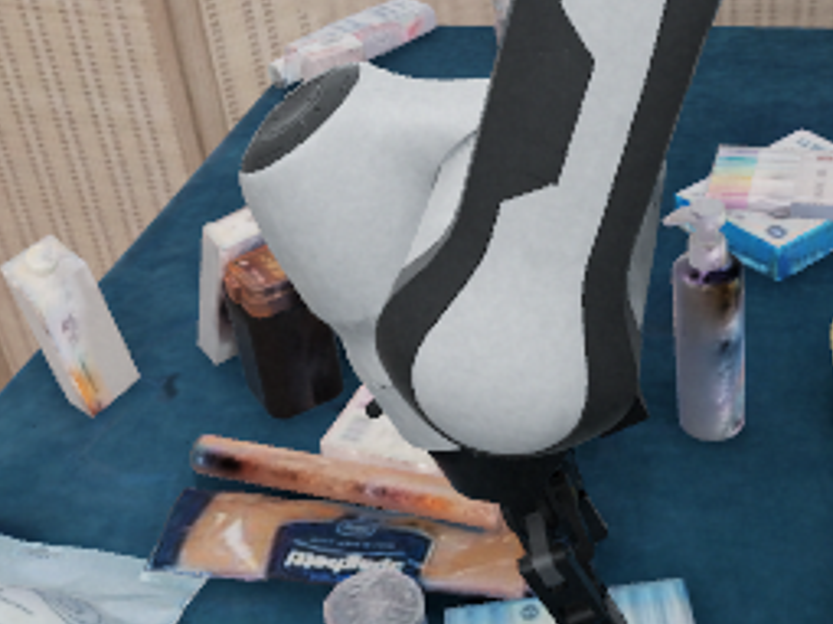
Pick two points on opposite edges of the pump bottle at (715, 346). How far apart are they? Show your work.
True size: about 4.4 cm
Endpoints: (677, 346), (743, 346)
Apparent size = 743 - 677 = 66 px
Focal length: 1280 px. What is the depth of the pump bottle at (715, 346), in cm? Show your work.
Depth = focal length * true size / apparent size = 1280 * 4.4 / 66 = 85.3 cm
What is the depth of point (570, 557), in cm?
62.9
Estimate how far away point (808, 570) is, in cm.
78.5
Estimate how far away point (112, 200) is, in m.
2.091
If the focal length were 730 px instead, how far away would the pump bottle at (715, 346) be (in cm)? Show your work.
Depth = focal length * true size / apparent size = 730 * 4.4 / 66 = 48.7 cm
